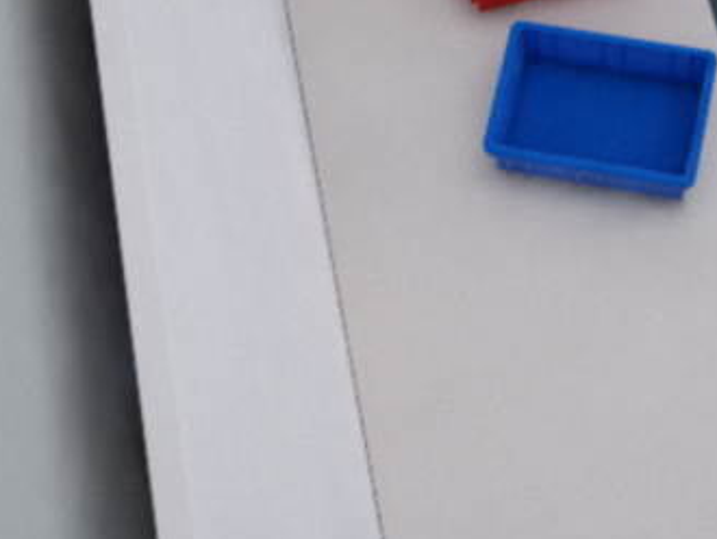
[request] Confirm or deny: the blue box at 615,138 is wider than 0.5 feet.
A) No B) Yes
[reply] B
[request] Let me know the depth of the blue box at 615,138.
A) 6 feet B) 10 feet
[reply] A
